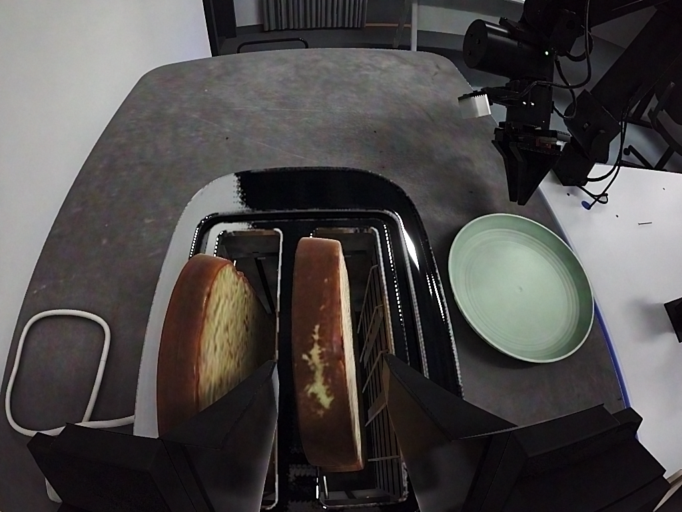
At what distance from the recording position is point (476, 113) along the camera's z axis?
33.6 centimetres

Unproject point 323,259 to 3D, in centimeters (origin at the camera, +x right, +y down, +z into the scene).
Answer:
(-0.7, 0.1, 13.5)

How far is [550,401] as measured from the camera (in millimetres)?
301

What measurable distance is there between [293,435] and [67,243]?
470mm

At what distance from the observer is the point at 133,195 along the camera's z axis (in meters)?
0.445

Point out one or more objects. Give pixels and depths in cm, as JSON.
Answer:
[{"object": "green plate", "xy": [528, 261], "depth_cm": 39.6}, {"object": "white power cord", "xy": [121, 422], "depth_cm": 25.0}, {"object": "bread slice", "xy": [326, 406], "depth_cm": 10.6}]

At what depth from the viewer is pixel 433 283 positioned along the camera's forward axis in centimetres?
17.2

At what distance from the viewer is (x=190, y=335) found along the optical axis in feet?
0.365

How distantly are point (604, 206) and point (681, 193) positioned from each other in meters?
0.325

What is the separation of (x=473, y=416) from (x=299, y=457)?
0.081 metres

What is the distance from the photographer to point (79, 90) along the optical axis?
452 millimetres

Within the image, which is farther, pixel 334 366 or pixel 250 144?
pixel 250 144

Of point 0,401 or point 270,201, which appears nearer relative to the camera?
point 270,201

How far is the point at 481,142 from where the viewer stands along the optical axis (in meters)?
0.539

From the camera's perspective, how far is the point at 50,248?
1.271ft

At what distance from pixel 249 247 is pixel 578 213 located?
498 millimetres

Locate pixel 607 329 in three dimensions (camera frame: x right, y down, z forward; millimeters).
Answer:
(340, 93, 344)

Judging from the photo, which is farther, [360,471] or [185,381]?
[360,471]
